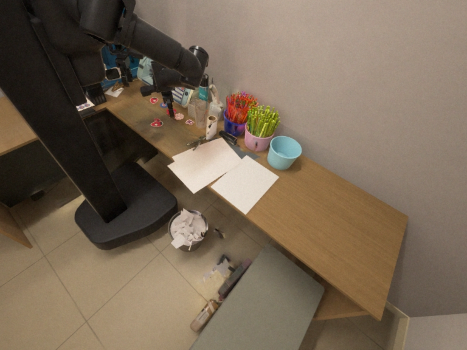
- depth reading for the white paper sheet at (200, 175): 101.6 cm
- the pale blue bucket at (286, 148) - width: 15.5 cm
- the tall clear cup at (202, 107) distance from lens: 120.4 cm
- depth reading for the pale blue bucket at (286, 148): 113.5 cm
